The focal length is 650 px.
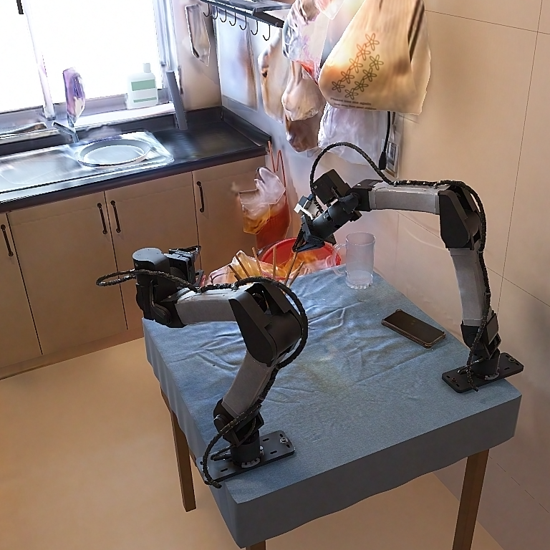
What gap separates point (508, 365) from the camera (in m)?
1.580

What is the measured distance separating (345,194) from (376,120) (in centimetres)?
54.1

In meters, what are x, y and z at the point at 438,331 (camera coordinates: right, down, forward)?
(0.430, 0.148, 1.708)

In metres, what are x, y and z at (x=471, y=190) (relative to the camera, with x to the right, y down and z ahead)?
(0.425, -0.182, 1.407)

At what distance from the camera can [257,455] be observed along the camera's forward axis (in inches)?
52.21

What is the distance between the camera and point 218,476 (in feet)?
4.261

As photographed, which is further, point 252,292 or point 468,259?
point 468,259

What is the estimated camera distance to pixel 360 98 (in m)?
1.793

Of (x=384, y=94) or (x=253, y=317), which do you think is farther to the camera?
(x=384, y=94)

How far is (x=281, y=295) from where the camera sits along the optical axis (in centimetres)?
113.3

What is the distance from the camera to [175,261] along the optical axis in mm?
1370

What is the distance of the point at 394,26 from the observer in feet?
5.544

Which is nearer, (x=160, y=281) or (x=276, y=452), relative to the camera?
(x=160, y=281)

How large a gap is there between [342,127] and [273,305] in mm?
985

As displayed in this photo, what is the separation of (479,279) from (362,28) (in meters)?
0.756

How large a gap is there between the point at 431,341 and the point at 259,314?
2.390ft

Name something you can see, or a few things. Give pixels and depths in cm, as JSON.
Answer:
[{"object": "big hanging bag", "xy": [371, 59], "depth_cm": 172.9}, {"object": "black smartphone", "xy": [412, 329], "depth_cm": 171.9}, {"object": "clear glass mug", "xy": [360, 254], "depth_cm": 186.9}]

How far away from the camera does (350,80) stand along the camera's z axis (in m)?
1.764
